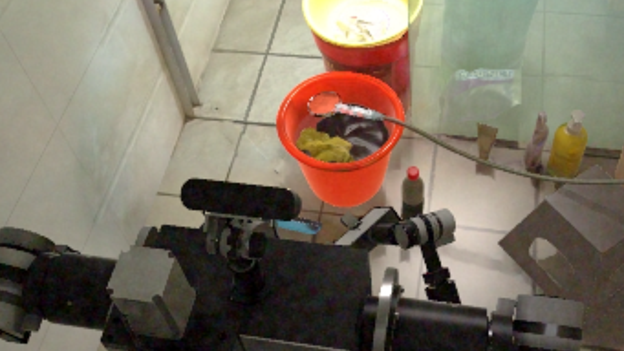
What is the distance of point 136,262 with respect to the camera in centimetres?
72.0

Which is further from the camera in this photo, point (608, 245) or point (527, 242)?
point (527, 242)

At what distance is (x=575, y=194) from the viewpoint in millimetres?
1801

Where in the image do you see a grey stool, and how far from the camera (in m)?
[568,222], 1.760 m

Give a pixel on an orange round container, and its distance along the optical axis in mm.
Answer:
(365, 88), 2052 mm

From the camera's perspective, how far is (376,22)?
6.691ft

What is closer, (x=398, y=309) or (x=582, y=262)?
(x=398, y=309)

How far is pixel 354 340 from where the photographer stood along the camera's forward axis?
1.052 metres

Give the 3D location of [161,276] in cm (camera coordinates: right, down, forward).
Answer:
(-14.1, 9.5, 70.8)

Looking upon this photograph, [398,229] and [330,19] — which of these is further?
[330,19]

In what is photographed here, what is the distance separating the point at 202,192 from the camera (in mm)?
1003

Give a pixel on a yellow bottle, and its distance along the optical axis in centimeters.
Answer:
(577, 136), 197.8 centimeters

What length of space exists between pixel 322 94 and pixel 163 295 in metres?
1.412

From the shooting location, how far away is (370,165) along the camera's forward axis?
1.920 metres

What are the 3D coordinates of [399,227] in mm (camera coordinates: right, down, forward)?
(175, 104, 1491)

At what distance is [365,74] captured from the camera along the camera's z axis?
6.804ft

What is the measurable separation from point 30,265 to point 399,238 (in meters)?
0.689

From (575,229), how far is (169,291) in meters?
1.281

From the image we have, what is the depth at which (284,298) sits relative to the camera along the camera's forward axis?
1.085 m

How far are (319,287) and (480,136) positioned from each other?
115.1cm
